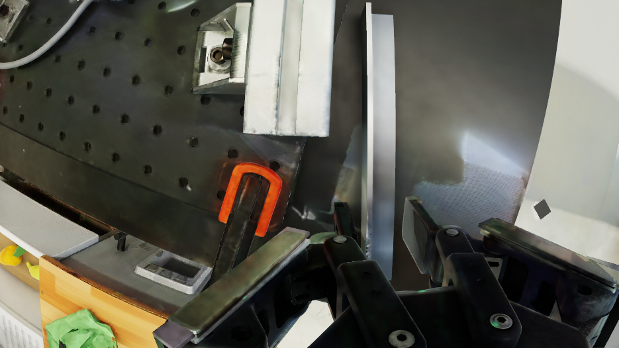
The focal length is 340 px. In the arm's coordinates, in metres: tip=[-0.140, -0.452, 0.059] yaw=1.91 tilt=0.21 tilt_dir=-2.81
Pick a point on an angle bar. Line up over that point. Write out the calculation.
Angle bar: pixel (376, 225)
Going straight down, the gripper lands at: (370, 212)
Gap right in the image ≈ 0.007 m
Gap up in the image ≈ -0.013 m
Image right, in the arm's axes = (cos(yaw), sin(yaw)) = (cos(1.91), sin(1.91)) = (-0.333, 0.943)
Image up, in the arm's axes = (-sin(yaw), cos(yaw)) = (-0.943, -0.333)
Move = gap right × image right + gap up × image up = 0.007 × (-0.333, 0.943) + (-0.013) × (-0.943, -0.333) = (0.010, 0.011) m
Goal = tip + move = (-0.140, -0.452) + (0.010, 0.011) = (-0.130, -0.441) m
Distance to move = √(0.010² + 0.011²) = 0.015 m
Lined up already (within 0.02 m)? 0.015 < 0.02, so yes
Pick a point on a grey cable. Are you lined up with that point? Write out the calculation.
Grey cable: pixel (50, 43)
Going straight down, the gripper lands at: (370, 212)
Gap right in the image ≈ -0.221 m
Gap up in the image ≈ 0.109 m
Image right, in the arm's axes = (cos(yaw), sin(yaw)) = (cos(1.91), sin(1.91)) = (-0.333, 0.943)
Image up, in the arm's axes = (-sin(yaw), cos(yaw)) = (-0.943, -0.333)
Move = gap right × image right + gap up × image up = -0.221 × (-0.333, 0.943) + 0.109 × (-0.943, -0.333) = (-0.029, -0.245) m
Goal = tip + move = (-0.140, -0.452) + (-0.029, -0.245) = (-0.169, -0.697) m
Distance to move = √((-0.029)² + (-0.245)²) = 0.247 m
Lined up (within 0.02 m)? 0.247 ≥ 0.02, so no
